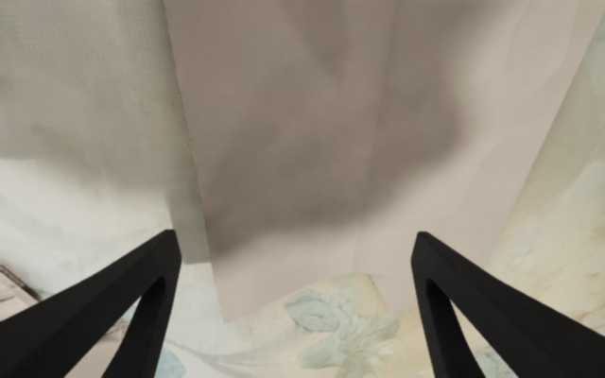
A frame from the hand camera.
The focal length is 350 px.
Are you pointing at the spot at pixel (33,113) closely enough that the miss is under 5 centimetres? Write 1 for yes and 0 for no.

0

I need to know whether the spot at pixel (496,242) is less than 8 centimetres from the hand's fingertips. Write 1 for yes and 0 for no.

0

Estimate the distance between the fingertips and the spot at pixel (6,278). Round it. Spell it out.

Fourteen centimetres.

